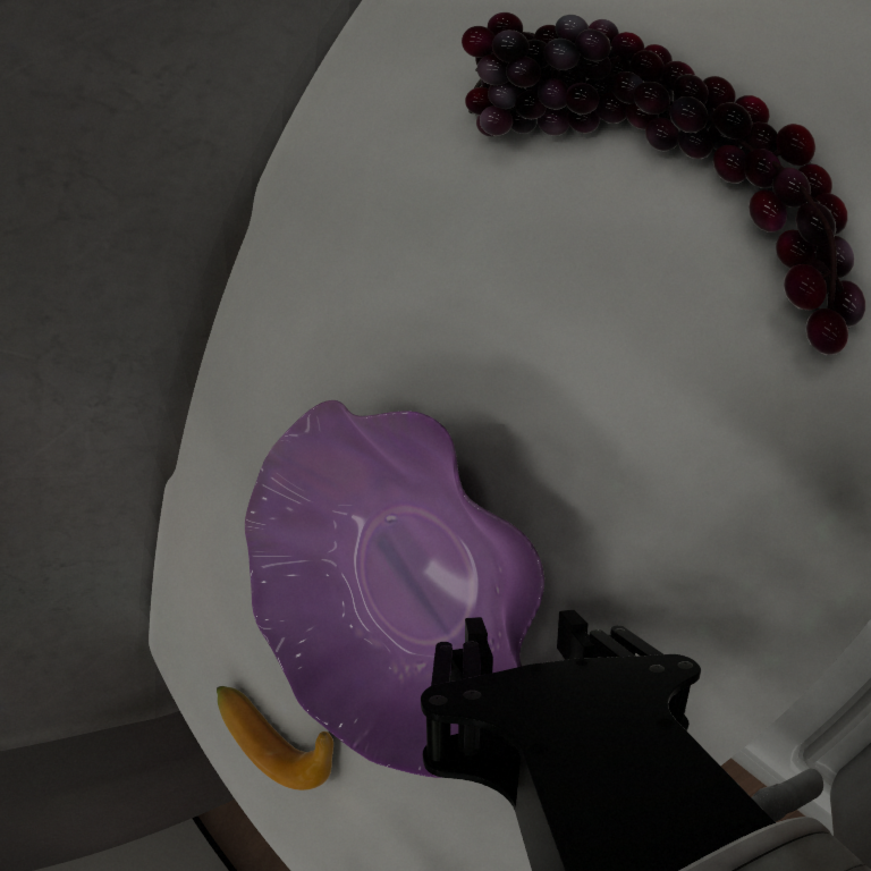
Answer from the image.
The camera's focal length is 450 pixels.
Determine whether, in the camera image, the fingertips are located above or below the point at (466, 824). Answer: Above
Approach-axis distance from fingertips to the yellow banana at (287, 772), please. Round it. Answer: 15 cm
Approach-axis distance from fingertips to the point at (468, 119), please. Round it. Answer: 6 cm
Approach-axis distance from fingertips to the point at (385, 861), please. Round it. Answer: 13 cm
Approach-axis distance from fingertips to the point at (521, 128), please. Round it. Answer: 3 cm
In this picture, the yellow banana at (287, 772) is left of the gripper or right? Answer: Left
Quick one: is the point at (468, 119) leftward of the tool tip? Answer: Yes
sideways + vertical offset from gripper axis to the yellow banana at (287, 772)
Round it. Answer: 17 cm to the left; 23 cm down
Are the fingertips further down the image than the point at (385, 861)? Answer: No
